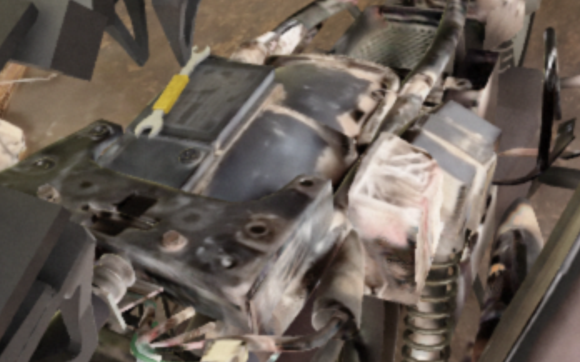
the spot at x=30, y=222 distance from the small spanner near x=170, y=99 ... 0.321 meters
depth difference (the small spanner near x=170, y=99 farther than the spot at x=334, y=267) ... 0.106 meters
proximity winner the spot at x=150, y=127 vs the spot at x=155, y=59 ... the spot at x=150, y=127
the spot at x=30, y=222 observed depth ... 0.181 meters
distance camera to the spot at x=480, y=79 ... 0.784 meters
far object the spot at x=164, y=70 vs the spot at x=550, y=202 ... the spot at x=164, y=70
